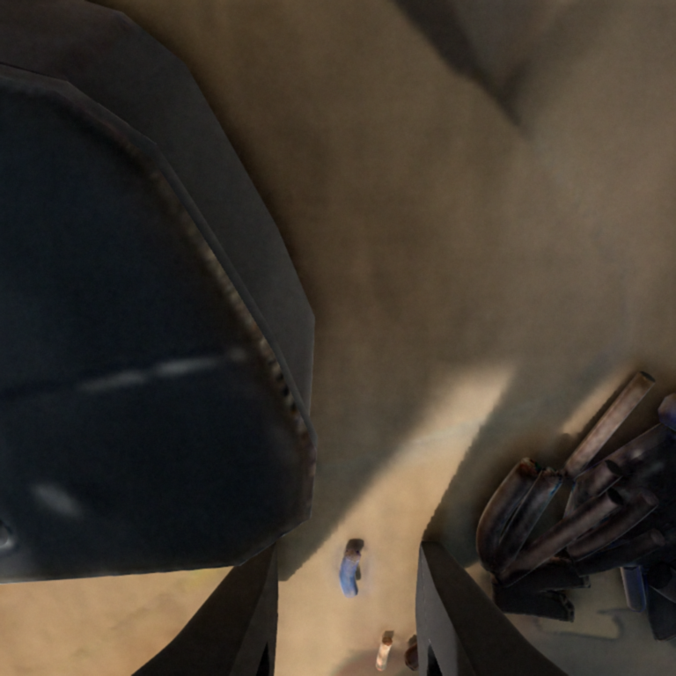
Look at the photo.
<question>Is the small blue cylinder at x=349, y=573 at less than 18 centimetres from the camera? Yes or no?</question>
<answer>yes</answer>
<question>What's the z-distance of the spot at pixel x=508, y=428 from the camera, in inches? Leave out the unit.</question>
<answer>3.7</answer>
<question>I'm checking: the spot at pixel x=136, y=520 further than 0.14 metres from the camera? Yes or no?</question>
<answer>no</answer>
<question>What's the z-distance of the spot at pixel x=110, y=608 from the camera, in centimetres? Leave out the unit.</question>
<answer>12.1</answer>
